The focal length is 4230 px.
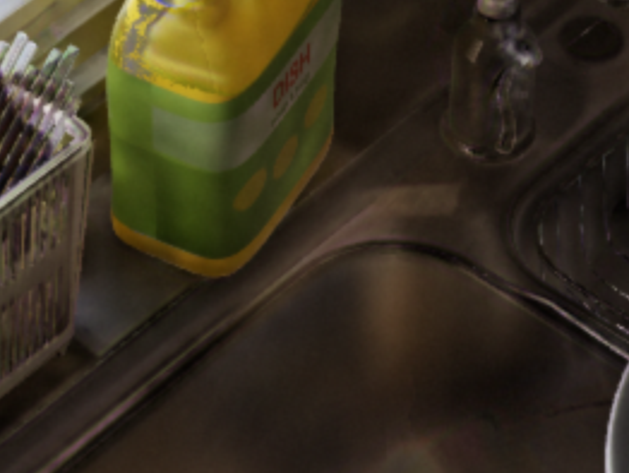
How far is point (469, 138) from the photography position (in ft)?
7.996

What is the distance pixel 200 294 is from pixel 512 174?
0.685ft

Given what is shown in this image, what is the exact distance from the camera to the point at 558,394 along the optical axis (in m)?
2.386

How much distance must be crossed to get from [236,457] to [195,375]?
9.4 centimetres

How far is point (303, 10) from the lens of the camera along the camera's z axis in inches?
90.49

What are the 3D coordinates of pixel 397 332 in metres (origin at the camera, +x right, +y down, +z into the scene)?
(0.048, 0.055, 2.438)

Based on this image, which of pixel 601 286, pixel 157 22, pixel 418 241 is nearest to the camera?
pixel 157 22

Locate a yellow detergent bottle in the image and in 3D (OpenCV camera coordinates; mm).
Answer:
[262, 94], at (-28, -76, 2278)

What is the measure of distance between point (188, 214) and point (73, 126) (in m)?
0.129

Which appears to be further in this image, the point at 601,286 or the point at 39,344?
the point at 601,286

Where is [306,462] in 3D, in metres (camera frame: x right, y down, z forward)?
(-0.005, 0.132, 2.475)

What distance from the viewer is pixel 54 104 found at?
2.221m

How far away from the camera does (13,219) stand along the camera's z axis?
7.222 ft

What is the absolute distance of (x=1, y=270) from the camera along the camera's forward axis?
2.214 metres

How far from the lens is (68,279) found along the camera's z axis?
7.473ft

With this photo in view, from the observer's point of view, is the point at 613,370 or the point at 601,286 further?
the point at 601,286

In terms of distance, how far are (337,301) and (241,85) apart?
0.655ft

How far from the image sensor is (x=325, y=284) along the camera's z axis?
7.849 feet
